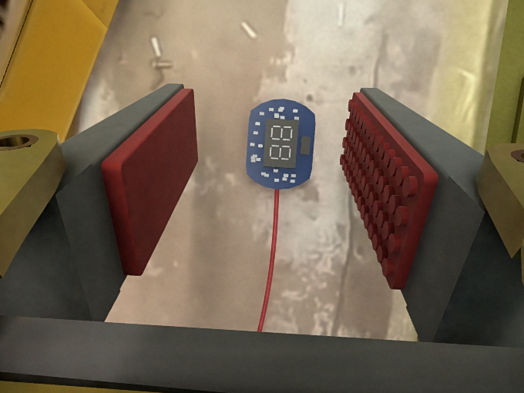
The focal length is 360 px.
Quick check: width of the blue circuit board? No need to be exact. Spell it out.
One inch
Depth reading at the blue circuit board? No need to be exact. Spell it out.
Five inches
